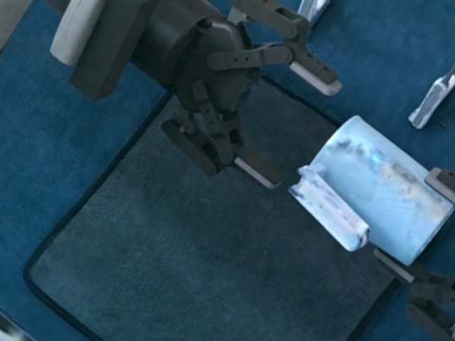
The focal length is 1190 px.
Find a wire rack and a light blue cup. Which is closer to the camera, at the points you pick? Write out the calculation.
Wire rack: at (447, 80), depth ≈ 106.6 cm
Light blue cup: at (410, 214), depth ≈ 86.8 cm
Comparison: 86.8 < 106.6
Closer: light blue cup
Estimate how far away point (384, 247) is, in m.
0.89
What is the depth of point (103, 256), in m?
1.10
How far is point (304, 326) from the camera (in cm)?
108.8
